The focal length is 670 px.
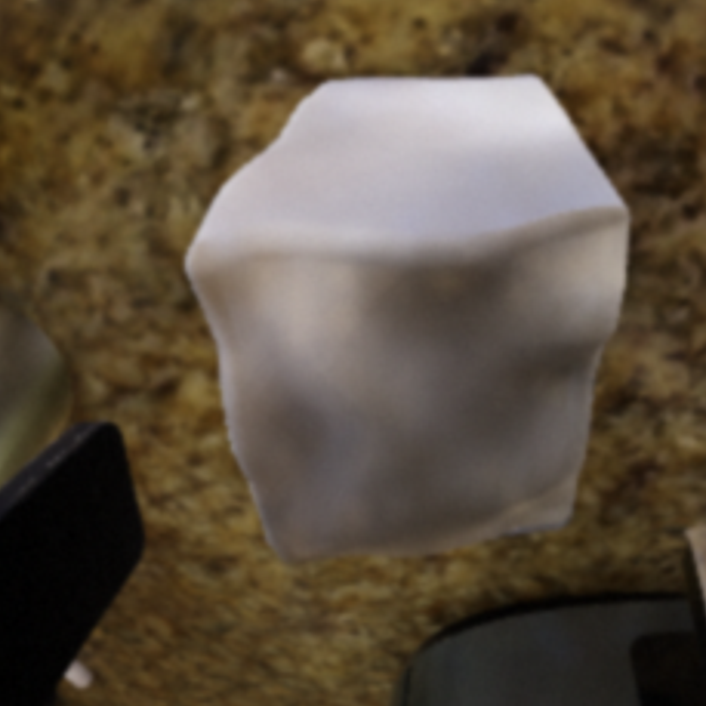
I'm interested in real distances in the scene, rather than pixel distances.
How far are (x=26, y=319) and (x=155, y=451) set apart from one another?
84mm

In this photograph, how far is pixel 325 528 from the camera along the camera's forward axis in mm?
126

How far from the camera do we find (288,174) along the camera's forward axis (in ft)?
0.391

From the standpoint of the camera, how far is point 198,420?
0.286 meters

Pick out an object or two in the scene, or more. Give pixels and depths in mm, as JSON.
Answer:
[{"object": "white small box", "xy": [393, 337], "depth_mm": 105}]

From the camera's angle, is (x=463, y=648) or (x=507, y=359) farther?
(x=463, y=648)

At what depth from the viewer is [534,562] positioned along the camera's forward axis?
12.35 inches

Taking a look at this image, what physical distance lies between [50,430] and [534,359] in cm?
22.3

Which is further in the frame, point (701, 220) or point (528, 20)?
point (701, 220)

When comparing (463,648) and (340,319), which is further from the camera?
(463,648)

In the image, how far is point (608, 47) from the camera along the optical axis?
18.0 cm

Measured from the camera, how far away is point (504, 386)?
0.118 m

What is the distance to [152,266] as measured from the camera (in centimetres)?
24.6

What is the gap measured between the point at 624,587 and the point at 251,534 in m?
0.197

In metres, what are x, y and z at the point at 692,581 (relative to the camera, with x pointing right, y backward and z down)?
(0.127, -0.223, 0.089)

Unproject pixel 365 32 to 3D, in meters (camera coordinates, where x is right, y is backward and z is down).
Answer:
(0.001, -0.189, -0.098)

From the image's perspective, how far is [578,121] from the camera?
195mm
